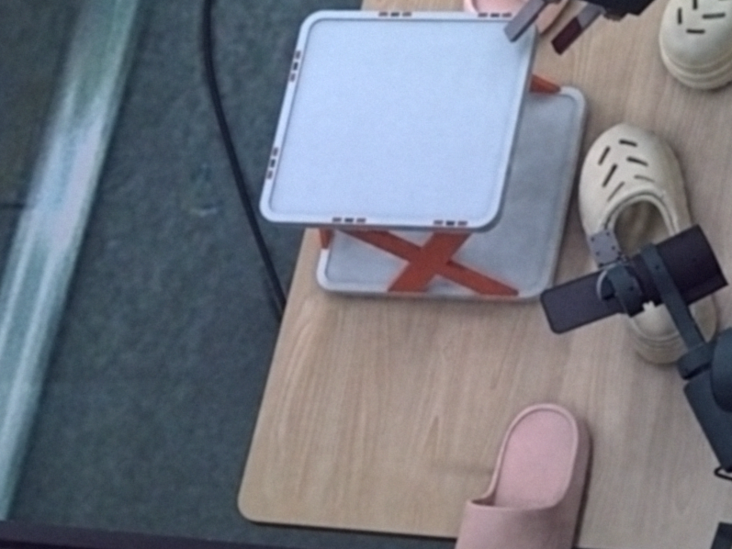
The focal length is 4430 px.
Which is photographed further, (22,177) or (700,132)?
(22,177)

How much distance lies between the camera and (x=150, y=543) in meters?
2.85

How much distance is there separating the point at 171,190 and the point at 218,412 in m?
0.33

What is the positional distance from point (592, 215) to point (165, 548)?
169.1cm

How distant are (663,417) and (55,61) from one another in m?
1.51

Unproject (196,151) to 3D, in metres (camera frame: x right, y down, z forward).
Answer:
(-0.213, -0.154, 5.553)

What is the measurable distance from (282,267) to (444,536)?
103.3 cm

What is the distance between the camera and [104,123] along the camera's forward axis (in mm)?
5622

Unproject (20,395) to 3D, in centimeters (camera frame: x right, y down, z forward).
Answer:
(-42.8, 15.0, 548.5)

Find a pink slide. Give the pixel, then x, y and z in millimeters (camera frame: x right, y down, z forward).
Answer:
(507, 515), at (139, 236, 4344)

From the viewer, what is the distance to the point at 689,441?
14.439ft

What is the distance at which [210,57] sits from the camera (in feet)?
18.38

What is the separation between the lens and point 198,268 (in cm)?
547.4

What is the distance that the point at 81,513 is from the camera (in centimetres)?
537.8

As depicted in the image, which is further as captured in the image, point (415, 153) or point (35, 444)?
point (35, 444)

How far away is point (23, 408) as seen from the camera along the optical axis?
17.962 feet

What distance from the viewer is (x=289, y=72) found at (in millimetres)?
5555
